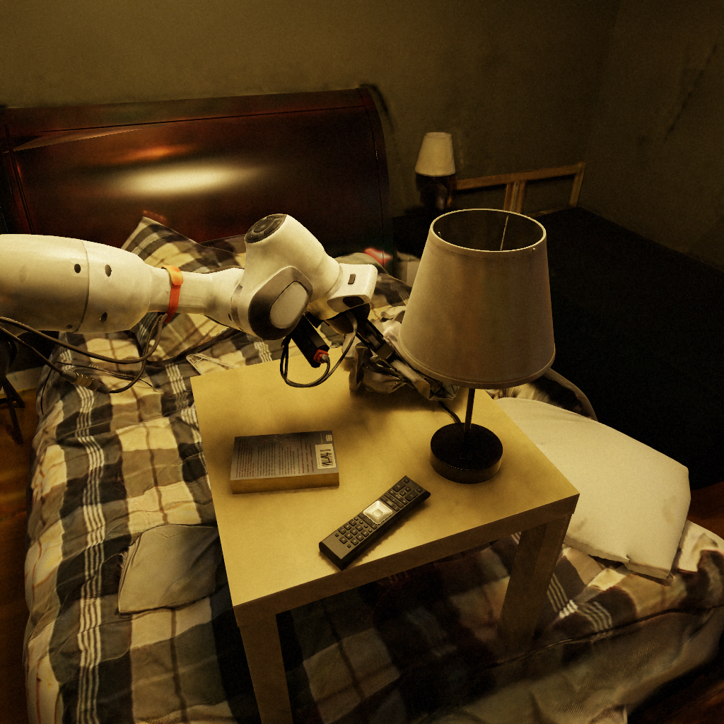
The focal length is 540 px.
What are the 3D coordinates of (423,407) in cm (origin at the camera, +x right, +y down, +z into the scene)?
(11.9, 8.8, 104.5)

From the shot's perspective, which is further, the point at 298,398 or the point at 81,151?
the point at 81,151

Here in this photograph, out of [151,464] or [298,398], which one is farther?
[151,464]

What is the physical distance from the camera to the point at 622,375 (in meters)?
2.127

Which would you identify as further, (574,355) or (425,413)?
(574,355)

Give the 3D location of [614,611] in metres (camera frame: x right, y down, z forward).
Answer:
(0.528, 0.522, 1.139)

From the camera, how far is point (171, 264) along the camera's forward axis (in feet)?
6.538

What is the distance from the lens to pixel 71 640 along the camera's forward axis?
1.056 m

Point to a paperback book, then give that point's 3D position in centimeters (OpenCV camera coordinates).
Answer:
(290, 452), at (-11.8, 15.1, 90.3)

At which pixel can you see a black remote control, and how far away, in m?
[383,519], 0.789 m

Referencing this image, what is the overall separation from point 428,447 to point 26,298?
2.106ft

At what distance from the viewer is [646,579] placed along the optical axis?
1190mm

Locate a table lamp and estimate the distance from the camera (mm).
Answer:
[490, 319], 667 mm

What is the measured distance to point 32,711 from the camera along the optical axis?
103.7 centimetres

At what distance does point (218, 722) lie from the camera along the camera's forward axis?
965mm

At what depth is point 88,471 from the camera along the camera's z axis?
1467mm

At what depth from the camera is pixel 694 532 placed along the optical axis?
1.266 m

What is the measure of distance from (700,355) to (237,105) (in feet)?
7.175

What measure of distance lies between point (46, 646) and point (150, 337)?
748 mm

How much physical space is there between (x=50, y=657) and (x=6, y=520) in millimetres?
1360
